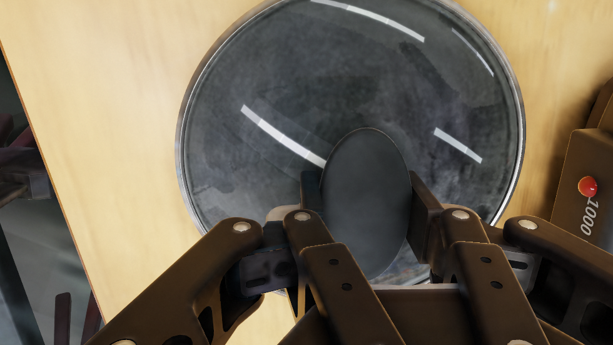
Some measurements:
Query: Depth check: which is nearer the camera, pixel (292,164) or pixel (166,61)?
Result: Pixel (292,164).
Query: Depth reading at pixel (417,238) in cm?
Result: Roughly 14.0 centimetres.
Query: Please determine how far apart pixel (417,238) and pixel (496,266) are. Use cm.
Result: Roughly 5.0 centimetres.
